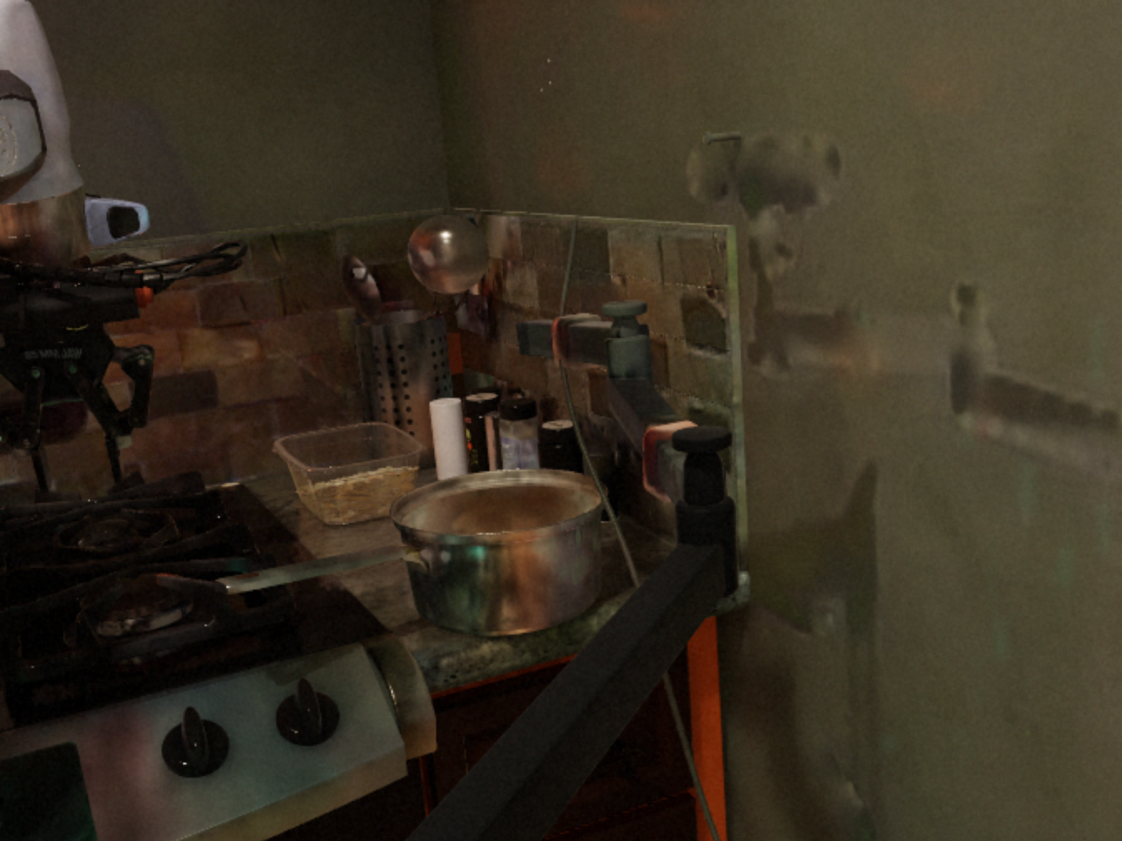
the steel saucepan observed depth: 939 mm
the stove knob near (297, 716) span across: 46 mm
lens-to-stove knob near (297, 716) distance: 899 mm
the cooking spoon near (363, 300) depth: 1448 mm
